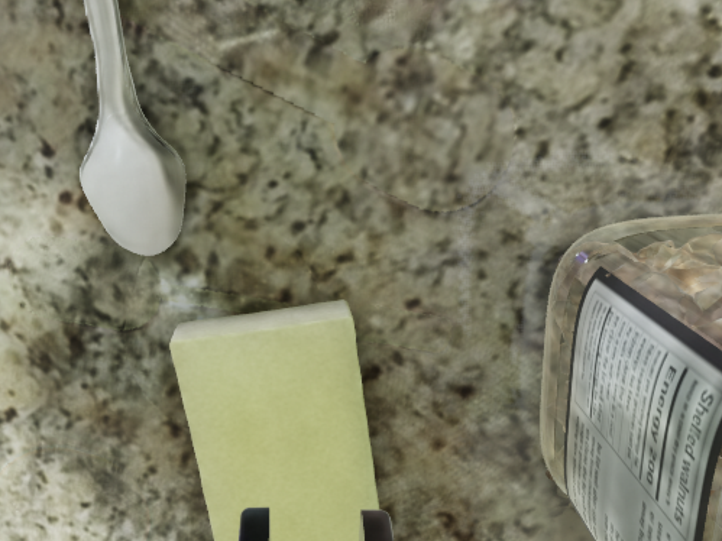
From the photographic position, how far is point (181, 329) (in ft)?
0.831

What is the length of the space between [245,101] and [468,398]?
0.147 metres

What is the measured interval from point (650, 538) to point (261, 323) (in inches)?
5.51

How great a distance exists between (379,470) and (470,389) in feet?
0.171

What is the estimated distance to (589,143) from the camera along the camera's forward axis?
0.255 metres

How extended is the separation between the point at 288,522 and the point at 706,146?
0.211 meters

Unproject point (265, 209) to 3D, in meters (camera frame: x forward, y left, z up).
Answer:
(0.251, 0.037, 0.022)

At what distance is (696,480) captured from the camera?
0.550 ft

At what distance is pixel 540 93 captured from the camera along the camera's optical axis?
24.8 centimetres

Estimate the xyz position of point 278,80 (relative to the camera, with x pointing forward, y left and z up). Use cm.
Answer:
(23.8, 3.0, 6.6)

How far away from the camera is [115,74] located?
0.229 m

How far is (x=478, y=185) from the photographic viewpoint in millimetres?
256

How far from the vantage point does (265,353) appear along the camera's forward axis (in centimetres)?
24.7

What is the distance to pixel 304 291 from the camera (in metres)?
0.262

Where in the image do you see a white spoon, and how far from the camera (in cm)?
(136, 217), 23.5 cm
